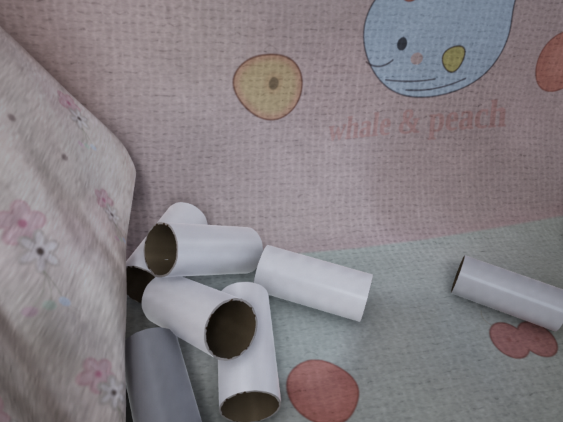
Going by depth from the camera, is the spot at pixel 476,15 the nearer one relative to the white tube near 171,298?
no
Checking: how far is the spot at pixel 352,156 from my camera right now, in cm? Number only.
55.1
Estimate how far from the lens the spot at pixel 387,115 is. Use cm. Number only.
55.4
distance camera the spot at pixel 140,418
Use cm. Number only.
32.2
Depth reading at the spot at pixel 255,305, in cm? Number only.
39.3
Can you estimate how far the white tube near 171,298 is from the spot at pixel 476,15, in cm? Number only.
42.7
